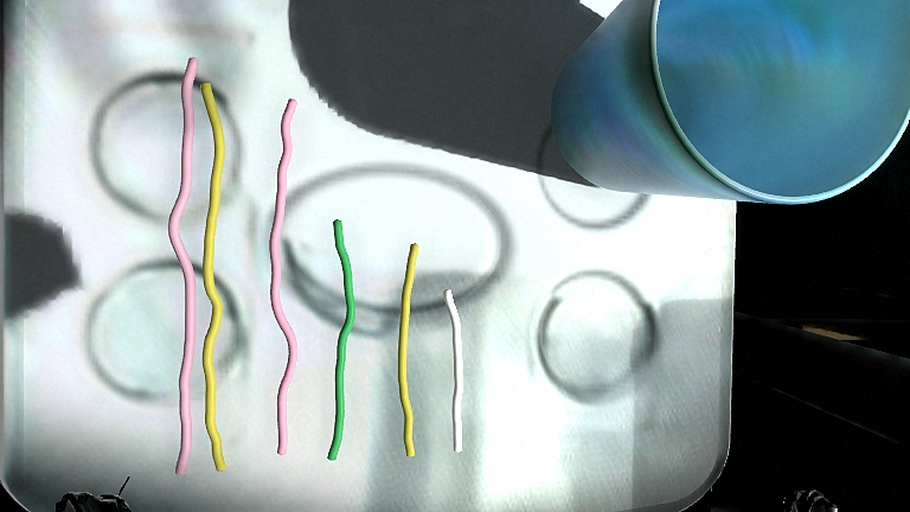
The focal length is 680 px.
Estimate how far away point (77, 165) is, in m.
0.207
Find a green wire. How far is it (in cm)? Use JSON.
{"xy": [348, 277], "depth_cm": 22.2}
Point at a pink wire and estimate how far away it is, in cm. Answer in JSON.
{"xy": [187, 268], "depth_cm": 21.1}
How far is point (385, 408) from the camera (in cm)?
22.9
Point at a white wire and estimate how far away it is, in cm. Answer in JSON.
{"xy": [457, 366], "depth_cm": 23.0}
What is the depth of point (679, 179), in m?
0.171
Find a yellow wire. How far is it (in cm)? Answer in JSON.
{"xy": [409, 279], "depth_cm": 22.6}
